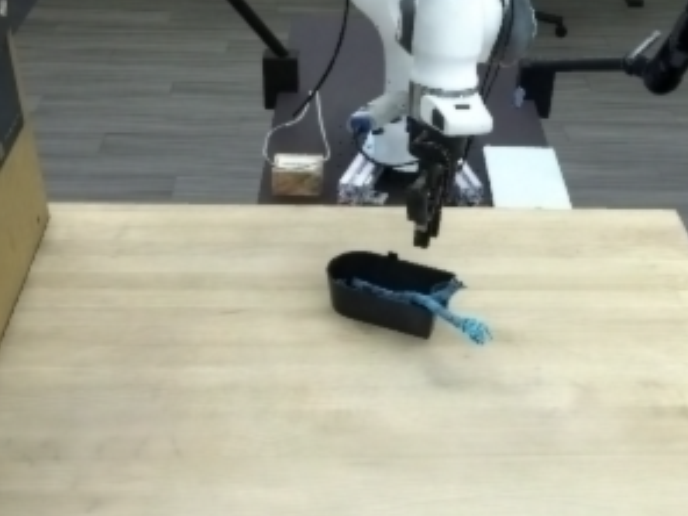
- distant one of the blue rope at (463, 326), point (484, 66): point (484, 66)
- depth diff point (347, 87) - point (36, 477) (m): 1.22
- point (484, 66) to the blue rope at (463, 326) straight line (m): 1.37
- point (552, 273) depth beyond point (572, 410) (m): 0.25
- point (591, 447) depth value (m): 1.20
